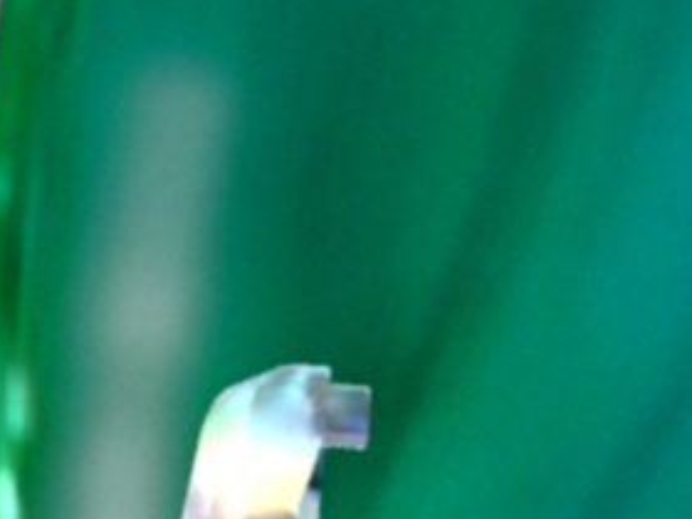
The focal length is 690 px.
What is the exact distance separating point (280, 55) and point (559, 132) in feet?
0.23

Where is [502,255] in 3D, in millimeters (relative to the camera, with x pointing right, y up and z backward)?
(41, 1, -177)

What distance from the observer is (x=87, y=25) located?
0.474 ft

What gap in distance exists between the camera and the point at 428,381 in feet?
0.63

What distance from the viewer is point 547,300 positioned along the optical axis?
184mm

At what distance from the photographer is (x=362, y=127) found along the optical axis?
6.30 inches

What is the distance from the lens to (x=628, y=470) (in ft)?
0.71

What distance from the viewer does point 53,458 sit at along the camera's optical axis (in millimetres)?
195

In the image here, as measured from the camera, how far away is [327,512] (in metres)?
0.21

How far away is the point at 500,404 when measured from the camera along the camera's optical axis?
19.7cm

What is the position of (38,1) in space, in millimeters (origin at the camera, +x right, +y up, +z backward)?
(-71, 60, -141)

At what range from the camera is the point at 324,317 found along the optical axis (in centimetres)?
18.1

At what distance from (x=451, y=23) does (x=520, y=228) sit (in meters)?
0.06

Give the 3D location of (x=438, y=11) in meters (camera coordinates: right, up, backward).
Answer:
(0.022, 0.057, -0.150)
